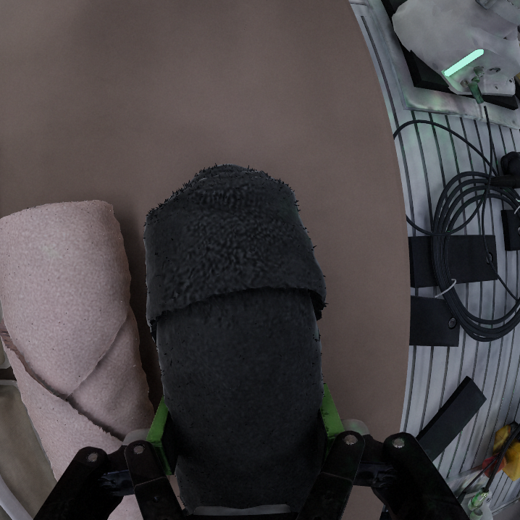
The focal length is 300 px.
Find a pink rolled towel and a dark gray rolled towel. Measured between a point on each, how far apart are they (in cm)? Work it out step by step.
Pink rolled towel: pixel (102, 394), depth ≈ 15.3 cm
Dark gray rolled towel: pixel (240, 332), depth ≈ 10.0 cm
Gap across the image ≈ 8.3 cm
Depth gap = 15.3 - 10.0 = 5.3 cm
Distance = √(gap across the image² + depth gap²) = √(8.3² + 5.3²) = 9.8 cm
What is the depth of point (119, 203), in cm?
19.4
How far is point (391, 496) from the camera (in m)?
0.09
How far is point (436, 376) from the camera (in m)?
0.34
